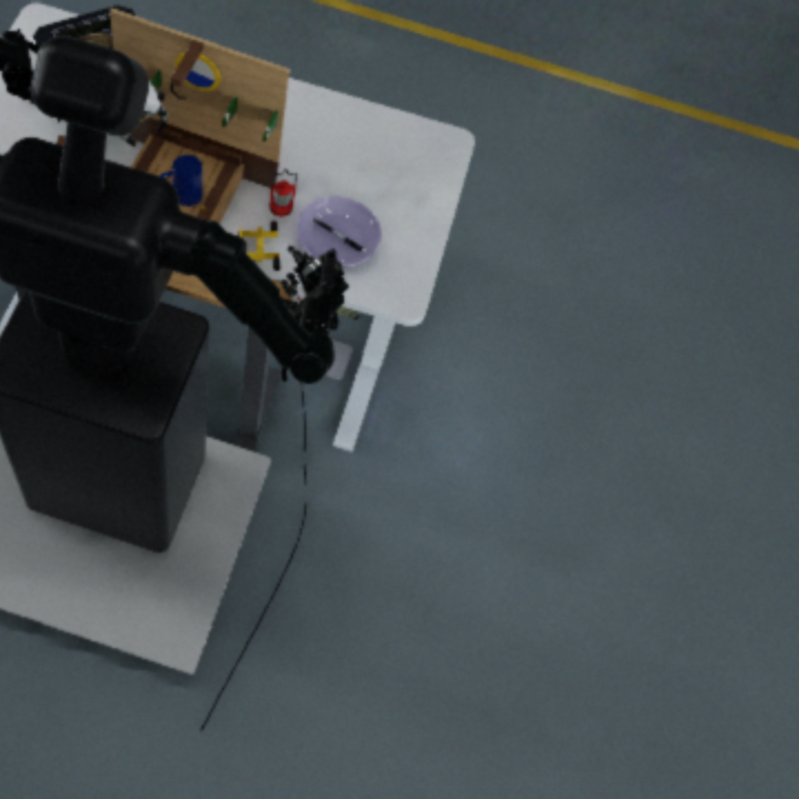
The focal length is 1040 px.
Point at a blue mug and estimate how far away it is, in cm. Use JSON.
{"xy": [191, 180], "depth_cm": 227.6}
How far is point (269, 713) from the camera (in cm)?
261.2
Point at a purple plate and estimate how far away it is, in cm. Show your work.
Location: (318, 243)
Endpoints: (299, 217), (379, 242)
Size in pixels = √((379 − 299)² + (242 − 217)²) = 84 px
Real size ≈ 19.4 cm
Distance from the camera = focal length × real size / size in pixels = 1040 × 19.4 / 84 = 240.2 cm
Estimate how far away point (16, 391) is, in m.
2.096
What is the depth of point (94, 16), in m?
2.413
